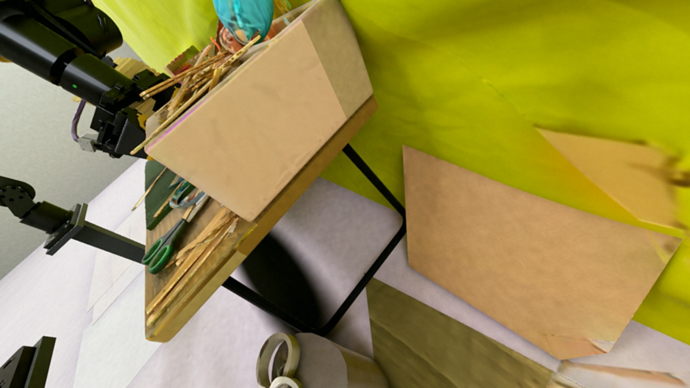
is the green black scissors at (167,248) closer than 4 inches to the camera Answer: No
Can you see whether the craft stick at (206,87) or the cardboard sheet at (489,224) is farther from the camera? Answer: cardboard sheet
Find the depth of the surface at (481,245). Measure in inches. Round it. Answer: 11
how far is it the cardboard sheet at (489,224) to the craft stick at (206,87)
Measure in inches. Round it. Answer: 12
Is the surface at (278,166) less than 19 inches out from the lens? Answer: Yes
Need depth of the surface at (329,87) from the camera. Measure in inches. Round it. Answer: 9
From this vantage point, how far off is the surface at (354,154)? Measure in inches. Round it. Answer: 13
